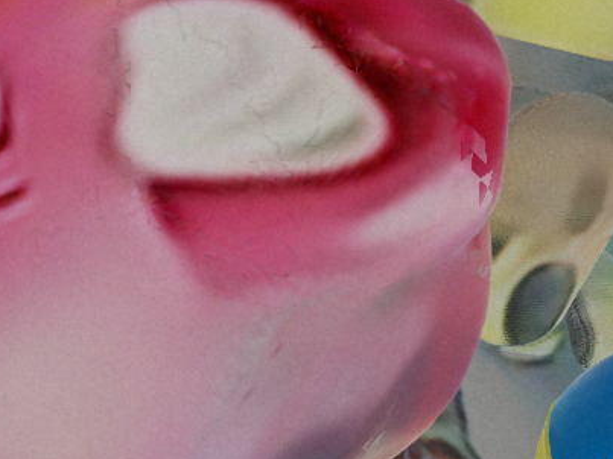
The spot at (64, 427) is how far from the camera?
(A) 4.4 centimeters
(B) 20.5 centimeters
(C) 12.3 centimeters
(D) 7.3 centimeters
C

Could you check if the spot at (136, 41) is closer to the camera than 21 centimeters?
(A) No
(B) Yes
B

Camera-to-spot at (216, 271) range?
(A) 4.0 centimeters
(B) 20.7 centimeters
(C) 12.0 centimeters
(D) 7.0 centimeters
C

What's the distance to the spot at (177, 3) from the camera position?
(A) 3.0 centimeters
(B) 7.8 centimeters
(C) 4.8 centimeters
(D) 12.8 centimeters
D

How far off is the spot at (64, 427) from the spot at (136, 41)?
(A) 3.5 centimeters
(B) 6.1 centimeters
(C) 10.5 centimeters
A

